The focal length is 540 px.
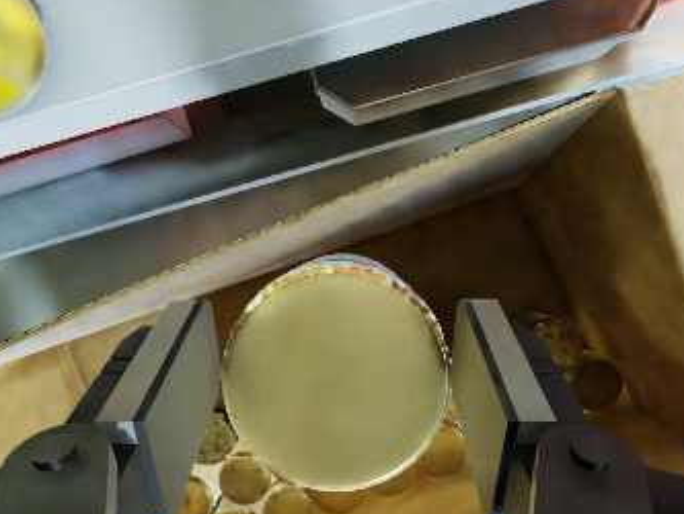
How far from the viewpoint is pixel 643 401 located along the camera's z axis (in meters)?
0.457

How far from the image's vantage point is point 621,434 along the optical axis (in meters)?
0.435

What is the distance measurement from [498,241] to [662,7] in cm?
23.3

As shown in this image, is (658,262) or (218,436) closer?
(658,262)

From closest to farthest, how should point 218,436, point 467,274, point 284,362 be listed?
1. point 284,362
2. point 218,436
3. point 467,274

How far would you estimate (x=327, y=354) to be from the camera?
11.2 centimetres

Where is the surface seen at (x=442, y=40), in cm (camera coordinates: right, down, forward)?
(6.1, -13.0, 33.8)

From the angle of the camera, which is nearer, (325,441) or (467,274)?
(325,441)

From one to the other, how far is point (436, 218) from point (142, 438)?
1.654ft

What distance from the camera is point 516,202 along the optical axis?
554mm

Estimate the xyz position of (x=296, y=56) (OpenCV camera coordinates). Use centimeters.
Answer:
(-1.7, -7.6, 21.5)

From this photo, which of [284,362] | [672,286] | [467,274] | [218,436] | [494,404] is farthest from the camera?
[467,274]

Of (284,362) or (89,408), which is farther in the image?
(284,362)

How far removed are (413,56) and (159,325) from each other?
0.951 ft

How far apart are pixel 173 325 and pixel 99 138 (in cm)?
36.6

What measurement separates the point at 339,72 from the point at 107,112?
0.162m

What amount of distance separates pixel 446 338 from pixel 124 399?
0.509 meters

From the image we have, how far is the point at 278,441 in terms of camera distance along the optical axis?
4.45 inches

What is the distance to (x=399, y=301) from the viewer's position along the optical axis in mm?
111

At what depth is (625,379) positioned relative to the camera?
481 mm

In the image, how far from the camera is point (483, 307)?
0.097 m

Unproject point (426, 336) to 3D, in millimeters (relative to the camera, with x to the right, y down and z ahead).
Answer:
(18, 17, 111)

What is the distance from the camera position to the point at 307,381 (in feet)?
0.370
